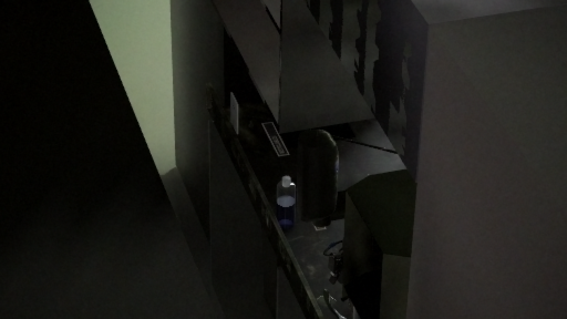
Prompt: Where along the depth axis is the clear bottle at (x=289, y=208), counting from the camera, in m? No need to be exact. Format: JSON
Response: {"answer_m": 4.8}

Prompt: Where along the depth axis is the surface at (x=296, y=212), counting from the camera, in m? No need to be exact. Format: JSON
Response: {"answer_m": 4.9}

Prompt: Where along the depth axis is the surface at (x=369, y=129), counting from the camera, in m? No need to be exact. Format: JSON
Response: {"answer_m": 5.3}

Prompt: Where along the depth axis is the surface at (x=403, y=250), counting from the camera, in m? No need to be exact. Format: JSON
Response: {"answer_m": 3.7}

